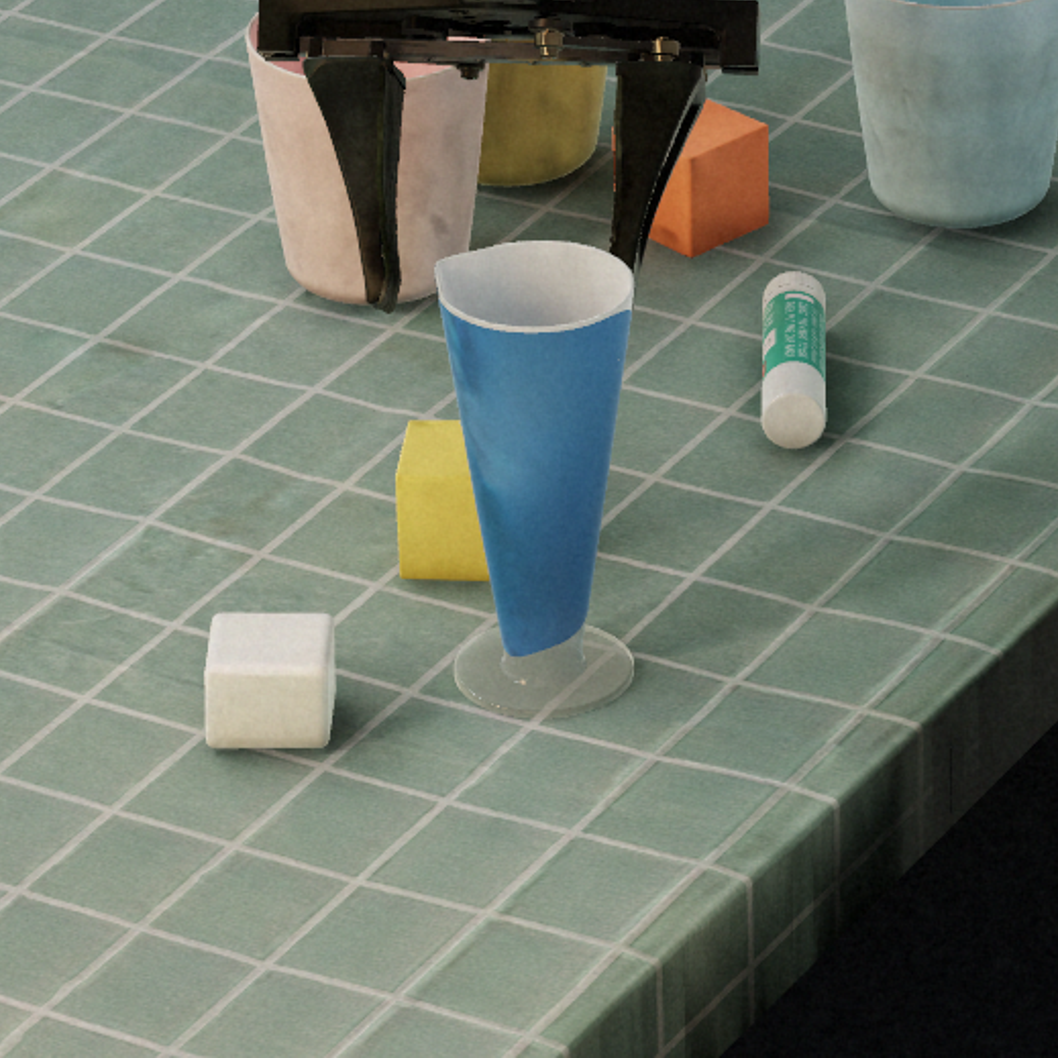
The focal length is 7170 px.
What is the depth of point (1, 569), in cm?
207.7
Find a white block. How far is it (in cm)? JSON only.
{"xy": [272, 706], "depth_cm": 197.4}
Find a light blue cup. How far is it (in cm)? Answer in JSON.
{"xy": [953, 7], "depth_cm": 220.9}
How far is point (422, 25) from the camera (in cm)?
205.1
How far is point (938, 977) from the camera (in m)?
3.264
